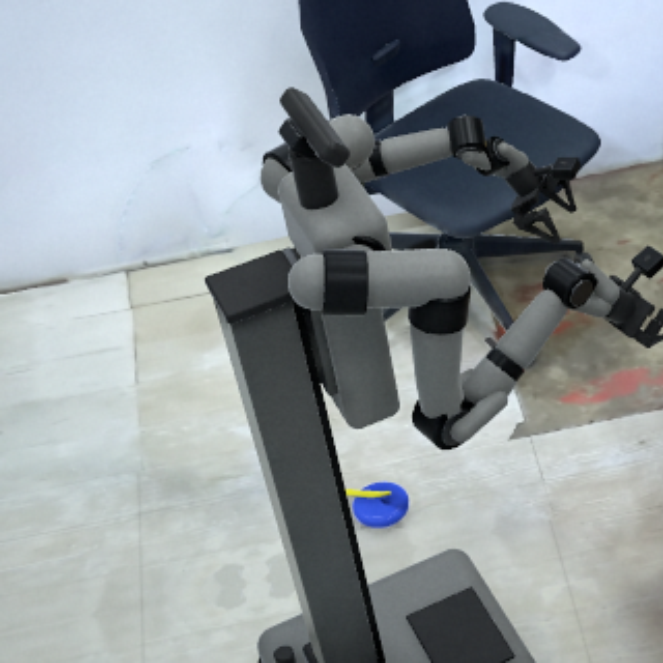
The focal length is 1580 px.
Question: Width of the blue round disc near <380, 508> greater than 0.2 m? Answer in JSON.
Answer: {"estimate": false}

